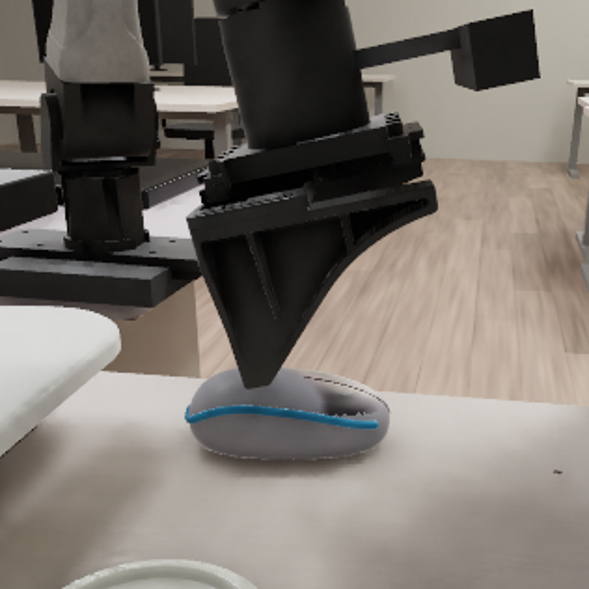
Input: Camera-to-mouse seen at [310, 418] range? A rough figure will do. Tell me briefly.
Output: About 0.39 meters.
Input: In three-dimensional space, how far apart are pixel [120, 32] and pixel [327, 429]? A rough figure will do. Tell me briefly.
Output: The distance is about 0.36 meters.
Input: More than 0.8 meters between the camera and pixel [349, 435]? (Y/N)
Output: N
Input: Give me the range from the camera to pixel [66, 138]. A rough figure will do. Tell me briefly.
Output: 0.62 meters, roughly.
